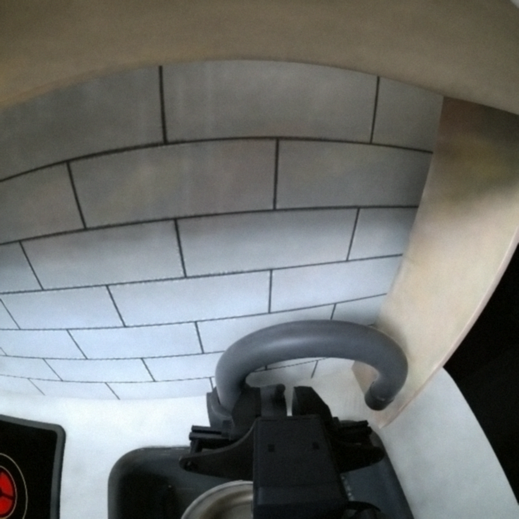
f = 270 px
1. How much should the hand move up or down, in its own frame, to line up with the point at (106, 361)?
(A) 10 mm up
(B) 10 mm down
(A) 10 mm up
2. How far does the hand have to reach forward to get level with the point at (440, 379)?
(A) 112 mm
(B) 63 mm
(B) 63 mm
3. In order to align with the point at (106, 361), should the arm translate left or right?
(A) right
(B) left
(B) left
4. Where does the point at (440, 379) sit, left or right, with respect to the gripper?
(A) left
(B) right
(B) right
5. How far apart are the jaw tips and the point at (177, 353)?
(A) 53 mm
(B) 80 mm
(B) 80 mm
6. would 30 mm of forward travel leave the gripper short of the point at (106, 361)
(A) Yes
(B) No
(B) No
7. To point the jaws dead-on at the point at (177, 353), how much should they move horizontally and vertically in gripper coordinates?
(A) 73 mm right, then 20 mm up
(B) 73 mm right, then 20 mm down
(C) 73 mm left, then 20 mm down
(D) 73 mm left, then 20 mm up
(D) 73 mm left, then 20 mm up
